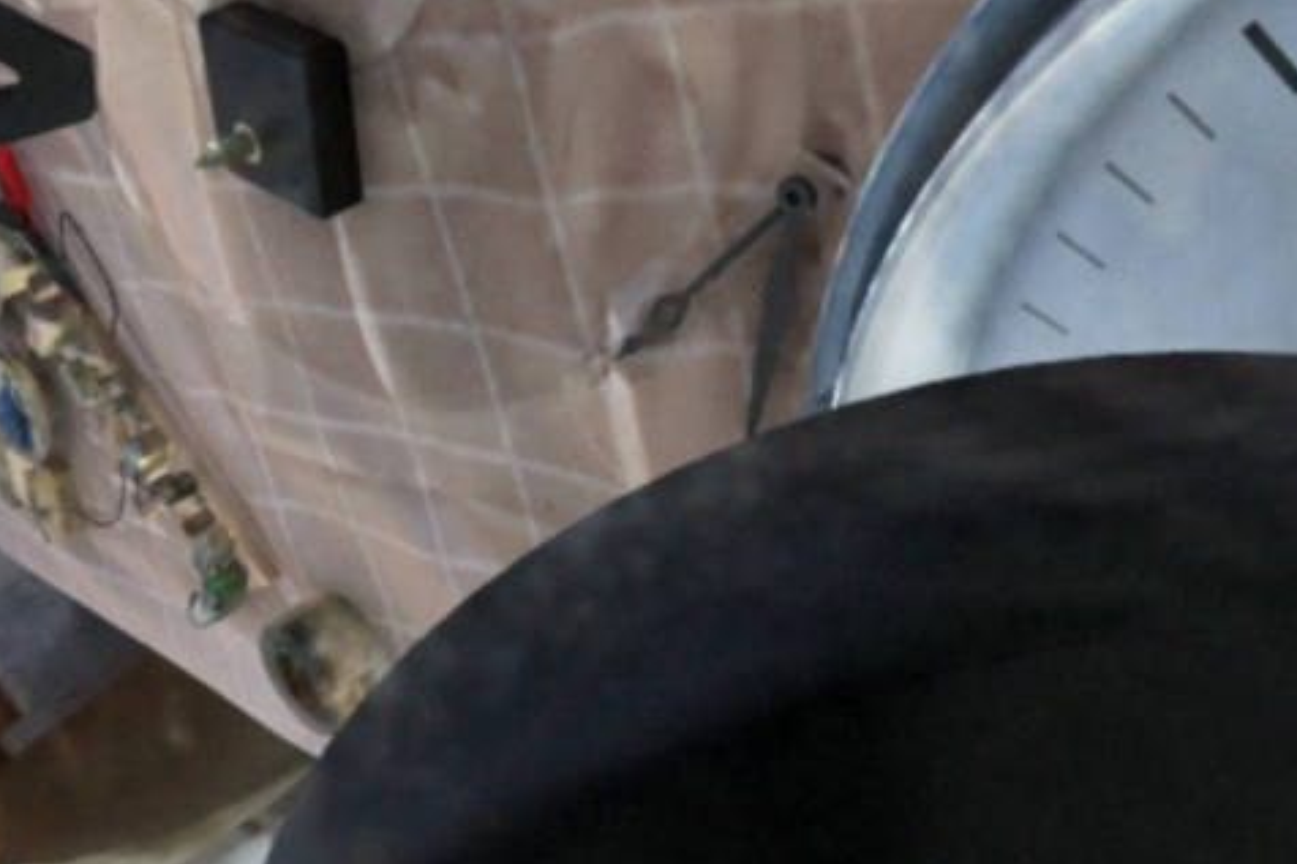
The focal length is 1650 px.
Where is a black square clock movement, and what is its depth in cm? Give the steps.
Pixel: (252, 55)
Endpoints: (277, 196), (281, 14)
Span in pixels = √((281 − 277)² + (196 − 14)²) = 182 px
Actual span ≈ 4.7 cm
Depth = focal length × actual span / span in pixels = 1650 × 4.7 / 182 = 42.6 cm
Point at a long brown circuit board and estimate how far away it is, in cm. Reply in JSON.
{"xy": [50, 301], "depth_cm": 57.9}
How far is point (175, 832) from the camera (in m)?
0.843
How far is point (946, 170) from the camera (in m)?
0.191
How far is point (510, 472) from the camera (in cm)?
42.7
